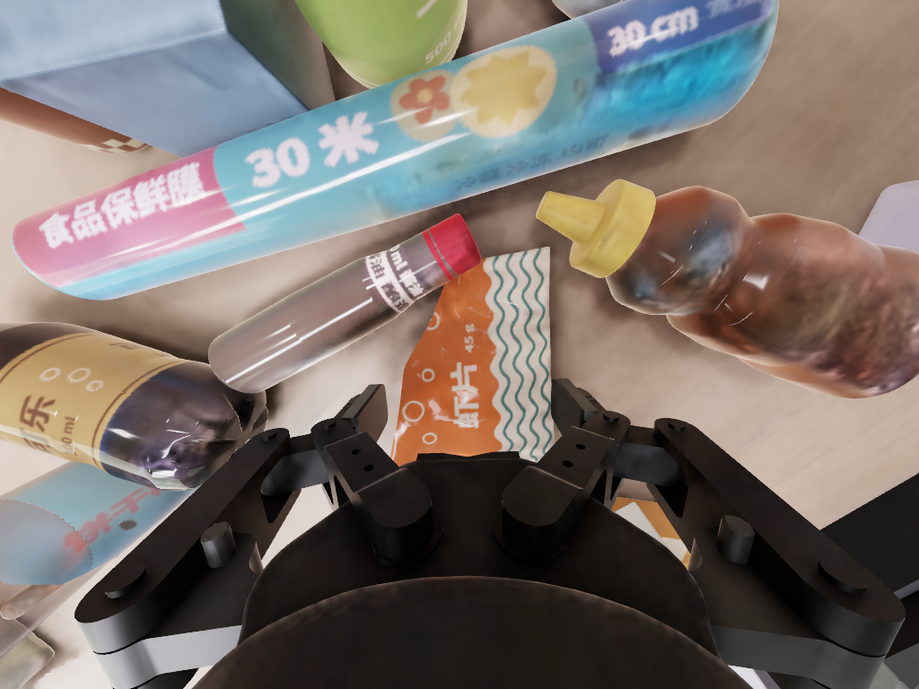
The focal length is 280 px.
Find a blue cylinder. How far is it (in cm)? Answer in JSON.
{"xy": [397, 128], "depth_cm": 9.8}
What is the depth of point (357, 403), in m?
0.123
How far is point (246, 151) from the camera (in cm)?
10.4
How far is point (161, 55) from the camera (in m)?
0.074
